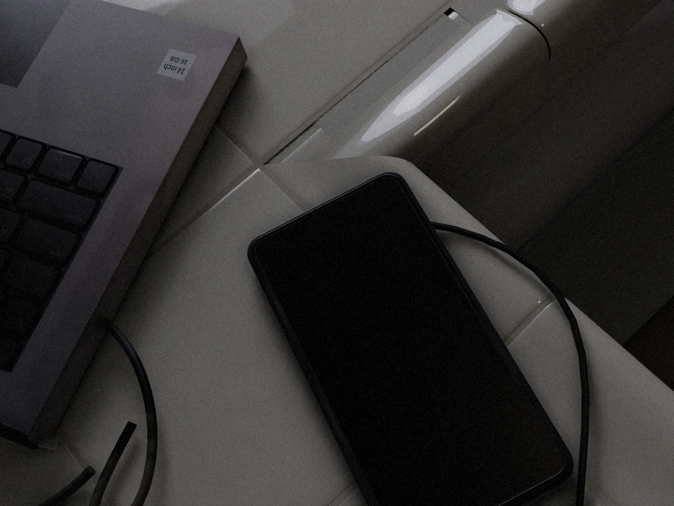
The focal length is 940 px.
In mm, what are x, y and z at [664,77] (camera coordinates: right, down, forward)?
(238, -128, 685)

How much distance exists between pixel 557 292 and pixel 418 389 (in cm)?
7.5

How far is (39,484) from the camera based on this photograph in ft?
1.380

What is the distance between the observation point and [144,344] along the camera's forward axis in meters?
0.441

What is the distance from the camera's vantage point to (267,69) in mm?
497

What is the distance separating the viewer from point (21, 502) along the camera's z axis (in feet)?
1.373

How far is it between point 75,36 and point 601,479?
341mm

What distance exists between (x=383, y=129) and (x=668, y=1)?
0.246 meters

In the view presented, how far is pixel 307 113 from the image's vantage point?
48.1 cm

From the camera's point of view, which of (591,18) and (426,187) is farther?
(591,18)

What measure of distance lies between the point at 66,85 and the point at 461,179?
9.02 inches

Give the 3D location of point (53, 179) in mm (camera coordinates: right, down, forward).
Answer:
(-139, -36, 461)

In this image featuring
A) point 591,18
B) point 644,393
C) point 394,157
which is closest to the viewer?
point 644,393

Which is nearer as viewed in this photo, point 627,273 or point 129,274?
point 129,274

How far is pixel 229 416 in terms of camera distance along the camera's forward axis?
42.0 centimetres

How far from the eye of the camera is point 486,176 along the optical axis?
0.582 metres

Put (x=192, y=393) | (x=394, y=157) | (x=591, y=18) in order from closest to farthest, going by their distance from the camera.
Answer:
(x=192, y=393) < (x=394, y=157) < (x=591, y=18)

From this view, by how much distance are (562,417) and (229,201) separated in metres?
0.189

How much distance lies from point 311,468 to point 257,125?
179 millimetres

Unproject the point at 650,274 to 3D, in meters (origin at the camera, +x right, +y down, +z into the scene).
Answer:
(0.367, 0.026, 1.103)

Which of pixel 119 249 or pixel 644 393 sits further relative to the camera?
pixel 119 249

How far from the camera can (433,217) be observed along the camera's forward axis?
0.439m

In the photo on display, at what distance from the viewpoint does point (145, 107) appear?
471 millimetres
